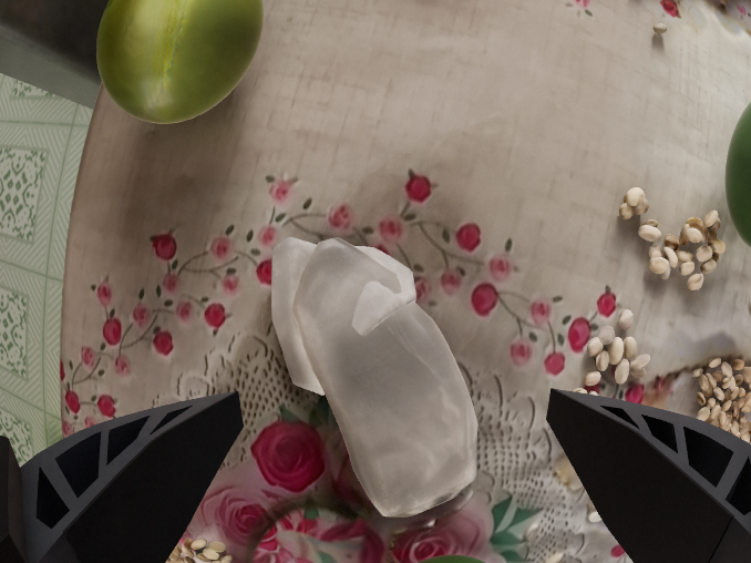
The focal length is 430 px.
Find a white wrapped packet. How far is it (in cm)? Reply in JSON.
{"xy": [422, 444], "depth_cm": 14.9}
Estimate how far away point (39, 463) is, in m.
0.058
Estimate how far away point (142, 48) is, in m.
0.104
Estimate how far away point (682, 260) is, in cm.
15.7
